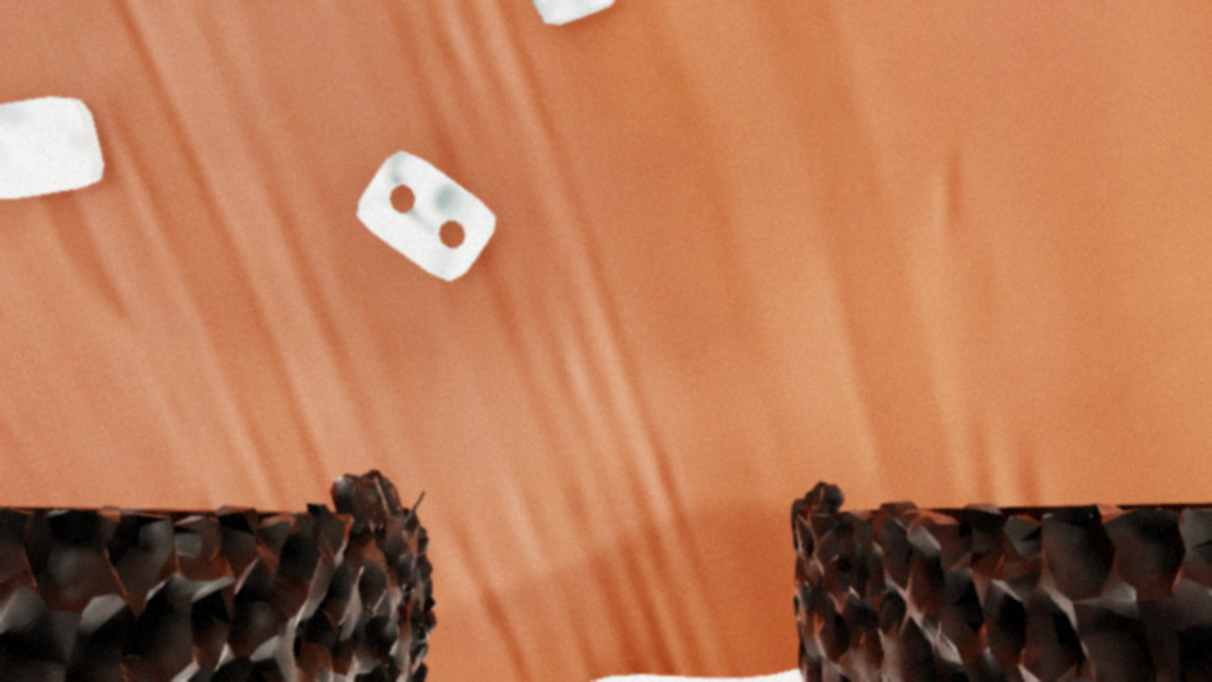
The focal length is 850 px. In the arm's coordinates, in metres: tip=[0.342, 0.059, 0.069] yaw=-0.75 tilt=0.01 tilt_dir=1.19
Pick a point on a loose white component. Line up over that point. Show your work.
Loose white component: at (392, 226)
Where the gripper would land: (607, 436)
Error right in the image ≈ -0.031 m
Error up in the image ≈ 0.033 m
Image right, in the arm's axes = (cos(yaw), sin(yaw)) = (cos(-0.75), sin(-0.75)) = (0.732, -0.682)
Image up, in the arm's axes = (-sin(yaw), cos(yaw)) = (0.682, 0.732)
Move = error right · image right + error up · image up = -0.031 · (0.732, -0.682) + 0.033 · (0.682, 0.732) = (0.000, 0.045) m
Goal = tip + move = (0.342, 0.059) + (0.000, 0.045) = (0.342, 0.104) m
Length of the move = √(0.000² + 0.045²) = 0.045 m
Already lined up (within 0.02 m)? 0.045 ≥ 0.02, so no
